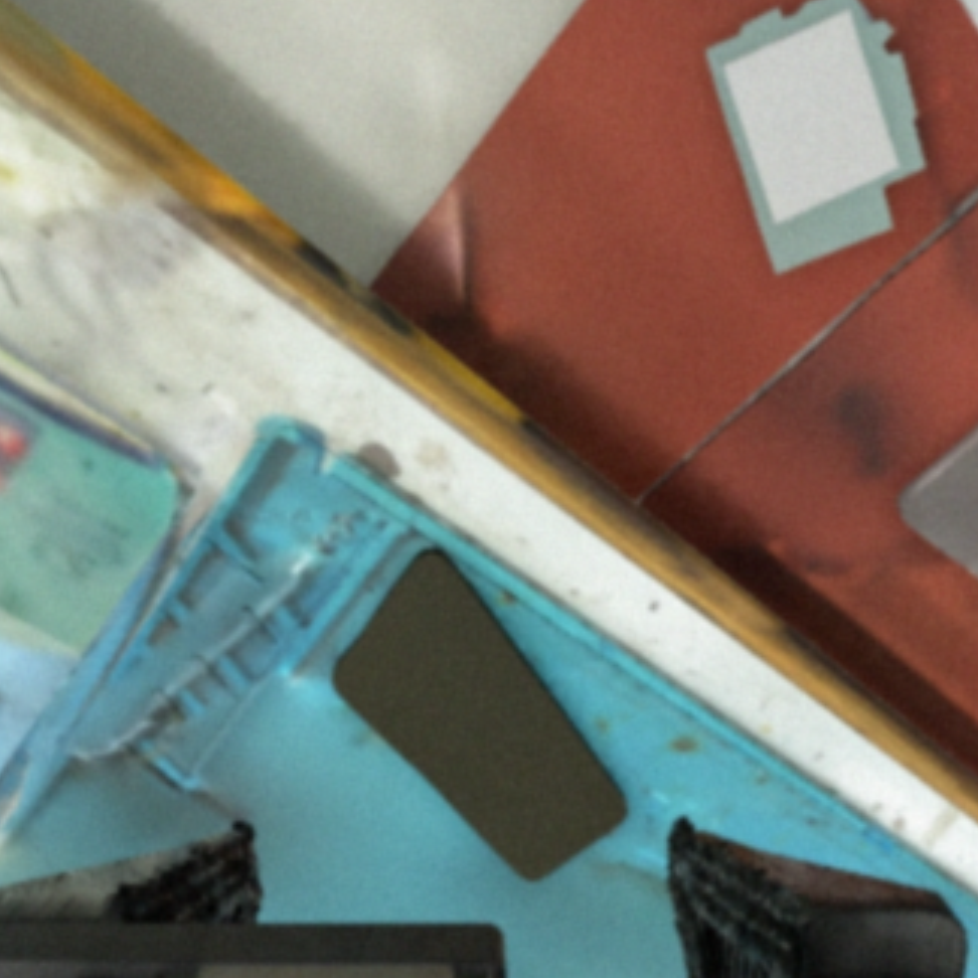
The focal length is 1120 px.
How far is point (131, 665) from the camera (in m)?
0.378
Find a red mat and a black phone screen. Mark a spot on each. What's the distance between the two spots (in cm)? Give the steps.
Red mat: pixel (562, 212), depth ≈ 32.2 cm
Black phone screen: pixel (436, 656), depth ≈ 36.1 cm
Gap across the image ≈ 13.6 cm
Depth gap = 36.1 − 32.2 = 3.9 cm
Total distance = √(gap across the image² + depth gap²) = √(13.6² + 3.9²) = 14.1 cm
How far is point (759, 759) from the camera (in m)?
0.386
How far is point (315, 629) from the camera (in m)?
0.363
